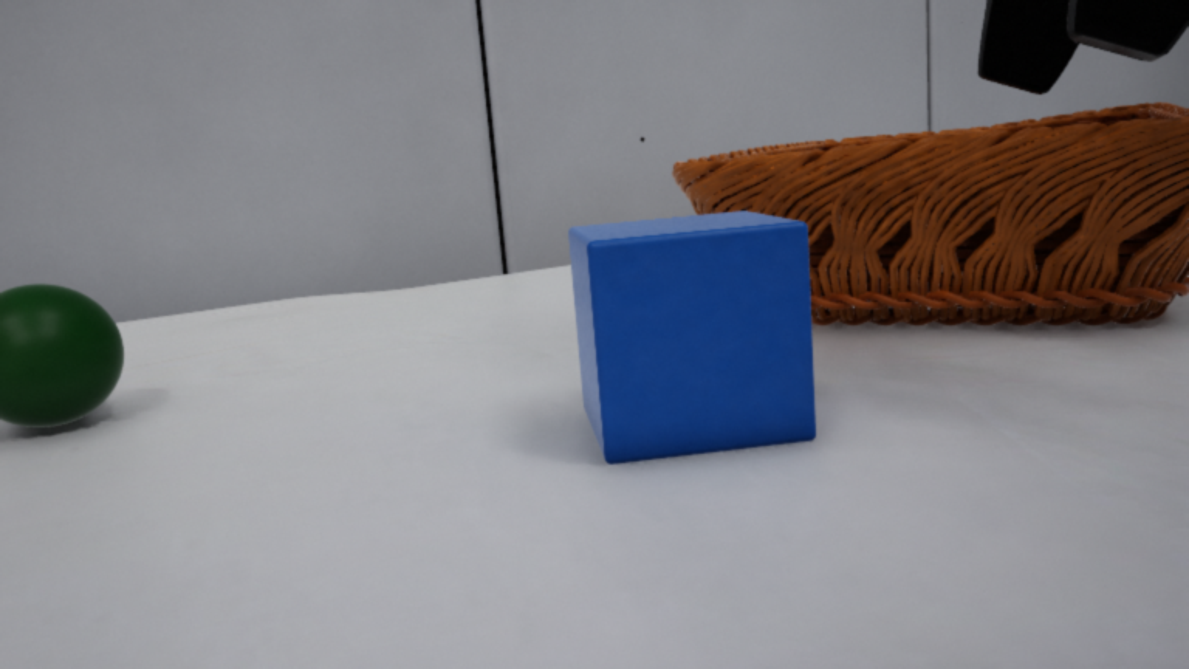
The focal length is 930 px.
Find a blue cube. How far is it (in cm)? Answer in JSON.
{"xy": [669, 358], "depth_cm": 20.5}
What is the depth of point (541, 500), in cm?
19.0
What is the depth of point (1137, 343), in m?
0.278
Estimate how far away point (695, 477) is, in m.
0.196
